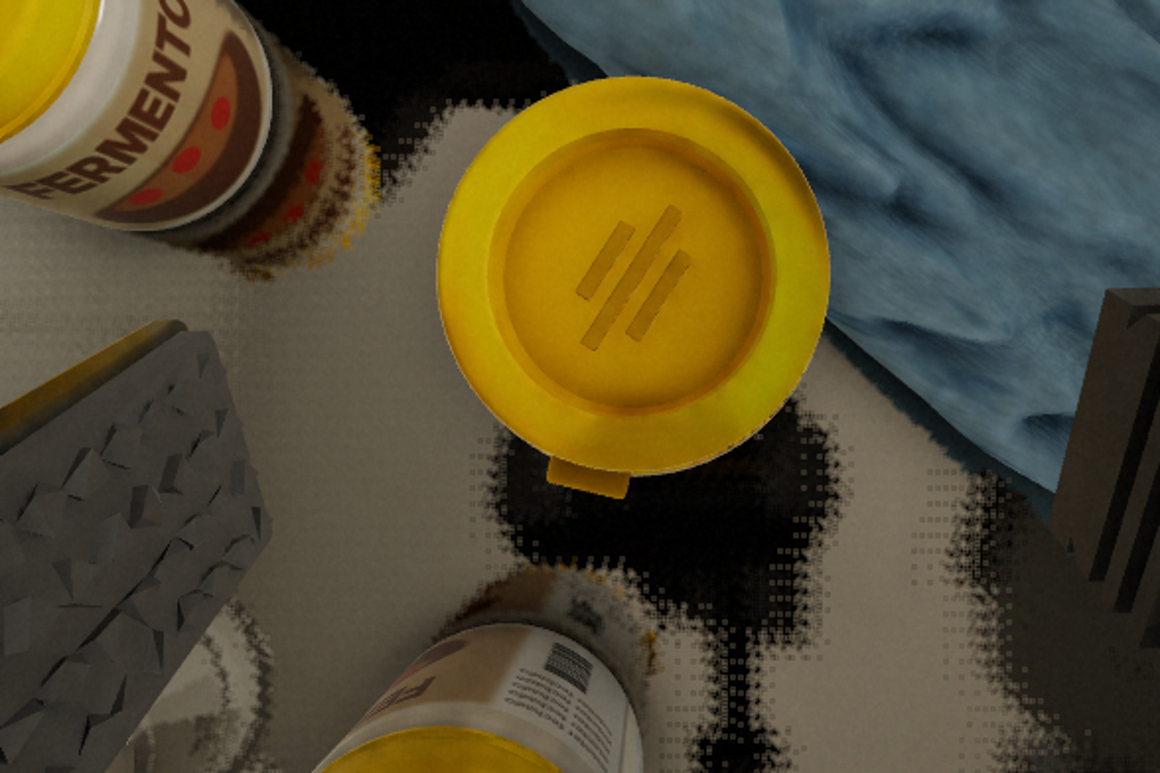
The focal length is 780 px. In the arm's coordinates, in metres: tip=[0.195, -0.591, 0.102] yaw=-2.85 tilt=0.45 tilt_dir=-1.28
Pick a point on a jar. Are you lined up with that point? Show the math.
Jar: at (117, 148)
Going straight down, the gripper lands at: (660, 414)
Error right in the picture ≈ -0.090 m
Error up in the picture ≈ 0.047 m
Picture right, in the arm's axes = (cos(yaw), sin(yaw)) = (cos(-2.85), sin(-2.85)) = (-0.958, -0.287)
Picture up, in the arm's axes = (-sin(yaw), cos(yaw)) = (0.287, -0.958)
Move = error right × picture right + error up × picture up = -0.090 × (-0.958, -0.287) + 0.047 × (0.287, -0.958) = (0.100, -0.019) m
Goal = tip + move = (0.195, -0.591) + (0.100, -0.019) = (0.295, -0.610) m
Distance to move = √(0.100² + (-0.019)²) = 0.102 m
Lined up (within 0.02 m)? 0.102 ≥ 0.02, so no
